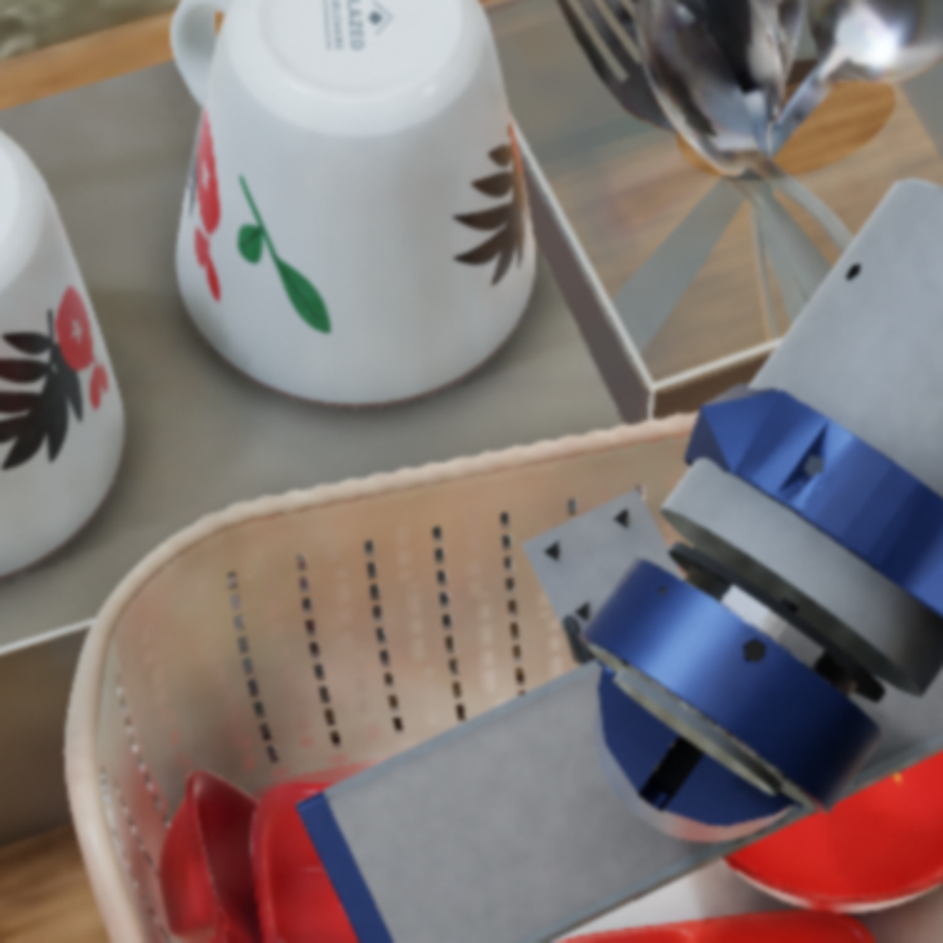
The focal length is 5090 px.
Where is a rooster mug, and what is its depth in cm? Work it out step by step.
Location: (328, 101)
Opposite edges: (185, 197), (517, 142)
Size in the image = sqrt((517 - 185)^2 + (197 - 142)^2) = 337 px
Physical size: about 7.6 cm
Distance from the camera = focal length * physical size / size in the image = 5090 * 7.6 / 337 = 114.8 cm
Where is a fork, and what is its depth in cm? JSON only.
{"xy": [634, 91], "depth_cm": 120.2}
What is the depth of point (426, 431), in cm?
115.9
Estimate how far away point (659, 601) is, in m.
0.828
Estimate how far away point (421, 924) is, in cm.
97.0
